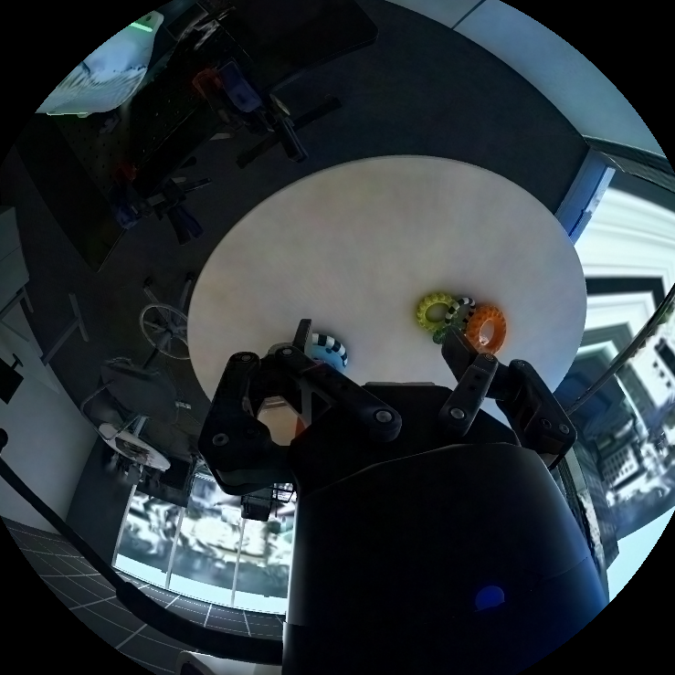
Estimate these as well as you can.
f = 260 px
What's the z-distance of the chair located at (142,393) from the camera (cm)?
About 119.1 cm.
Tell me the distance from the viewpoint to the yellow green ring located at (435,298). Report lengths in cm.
Approximately 36.0 cm.
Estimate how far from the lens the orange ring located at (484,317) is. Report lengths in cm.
Roughly 35.6 cm from the viewpoint.
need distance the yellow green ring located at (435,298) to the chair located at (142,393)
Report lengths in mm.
It comes to 1567 mm.
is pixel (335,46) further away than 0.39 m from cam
no
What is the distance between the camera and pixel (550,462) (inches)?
Approximately 2.9 in.
